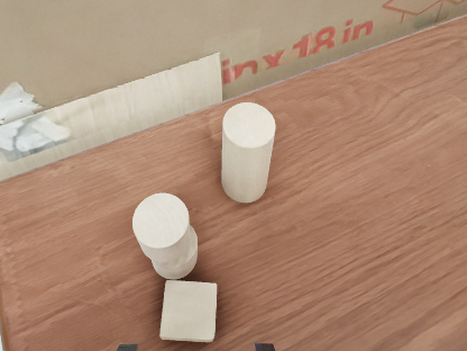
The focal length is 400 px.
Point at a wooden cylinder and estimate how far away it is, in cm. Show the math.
Position in the image: (154, 226)
Opposite edges: (161, 193), (161, 261)
Span in the image = 261 − 193 = 68 px
Actual span ≈ 3.7 cm
Distance from the camera = focal length × actual span / span in the image = 400 × 3.7 / 68 = 21.8 cm
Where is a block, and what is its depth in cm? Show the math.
Position in the image: (185, 320)
Opposite edges: (162, 309), (215, 312)
Span in the image = √((215 − 162)² + (312 − 309)²) = 53 px
Actual span ≈ 2.9 cm
Distance from the camera = focal length × actual span / span in the image = 400 × 2.9 / 53 = 21.9 cm
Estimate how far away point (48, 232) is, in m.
0.26
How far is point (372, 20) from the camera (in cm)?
36.1
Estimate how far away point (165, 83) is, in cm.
30.2
